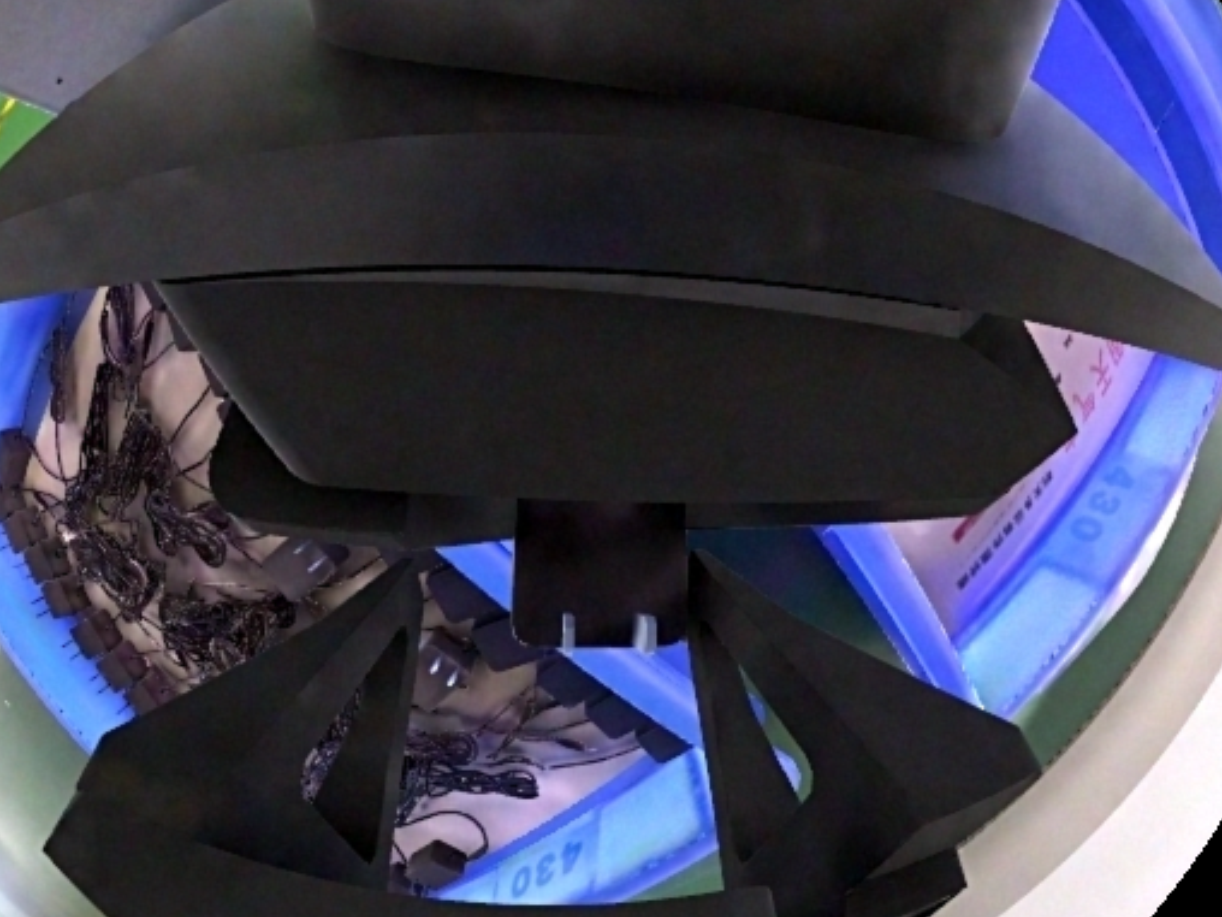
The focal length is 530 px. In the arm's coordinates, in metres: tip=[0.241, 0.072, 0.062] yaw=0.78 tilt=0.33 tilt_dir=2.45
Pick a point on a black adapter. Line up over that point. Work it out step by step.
Black adapter: at (434, 865)
Where the gripper would land: (553, 557)
Offset right in the image ≈ -0.106 m
Offset up in the image ≈ -0.356 m
Image right, in the arm's axes = (cos(yaw), sin(yaw)) = (cos(0.78), sin(0.78)) = (0.711, 0.703)
Image up, in the arm's axes = (-sin(yaw), cos(yaw)) = (-0.703, 0.711)
Move = offset right · image right + offset up · image up = -0.106 · (0.711, 0.703) + (-0.356) · (-0.703, 0.711) = (0.175, -0.328) m
Target = tip + move = (0.241, 0.072) + (0.175, -0.328) = (0.416, -0.256) m
Distance to move = √(0.175² + (-0.328)²) = 0.372 m
Lined up before the move (within 0.02 m)? 0.372 ≥ 0.02, so no
